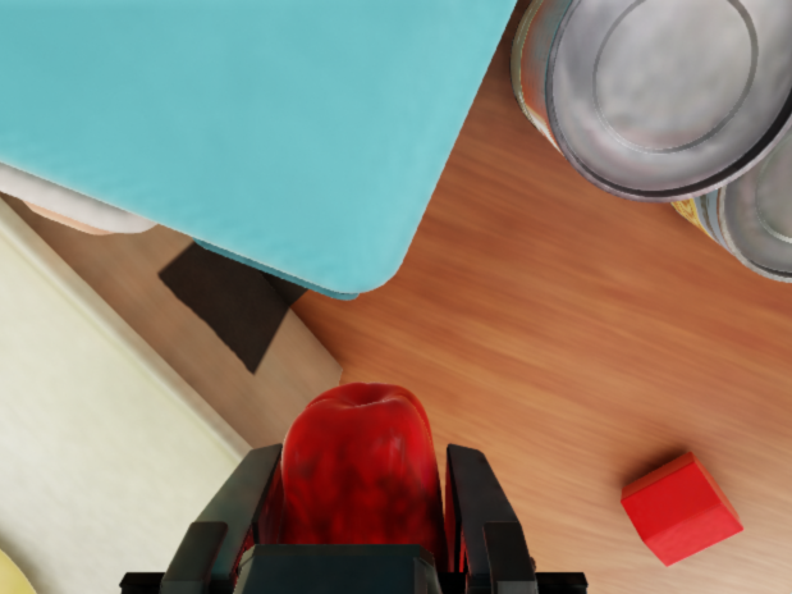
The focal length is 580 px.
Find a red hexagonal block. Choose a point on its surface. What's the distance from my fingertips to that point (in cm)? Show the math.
Where the fingertips would meet: pixel (364, 486), depth ~ 16.3 cm
Red hexagonal block: pixel (686, 496), depth ~ 27.3 cm
Forward = object depth - fingertip depth = 27.3 - 16.3 = 11.0 cm
Right of the fingertips ~ 14.4 cm
Down from the fingertips ~ 3.9 cm
Total distance = sqrt(forward**2 + right**2 + down**2) = sqrt(11.0**2 + 14.4**2 + 3.9**2) = 18.5 cm
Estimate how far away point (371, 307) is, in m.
0.270
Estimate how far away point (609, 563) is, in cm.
33.4
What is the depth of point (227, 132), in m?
0.102
